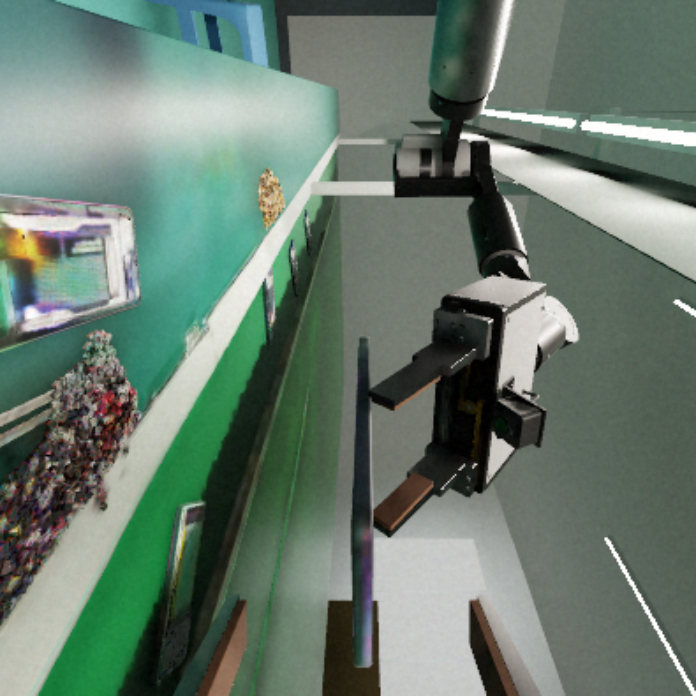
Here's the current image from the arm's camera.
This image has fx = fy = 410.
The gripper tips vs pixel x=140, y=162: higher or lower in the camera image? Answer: lower
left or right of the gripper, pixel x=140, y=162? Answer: left
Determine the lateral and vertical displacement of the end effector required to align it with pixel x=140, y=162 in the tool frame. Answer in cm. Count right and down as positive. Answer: -19, -23
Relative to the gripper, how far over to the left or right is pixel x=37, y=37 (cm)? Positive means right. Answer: -19
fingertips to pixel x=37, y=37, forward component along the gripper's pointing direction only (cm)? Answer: 10
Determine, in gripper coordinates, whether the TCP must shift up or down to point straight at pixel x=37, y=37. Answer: up
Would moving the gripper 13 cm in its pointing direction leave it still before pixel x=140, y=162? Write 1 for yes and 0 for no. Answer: 1
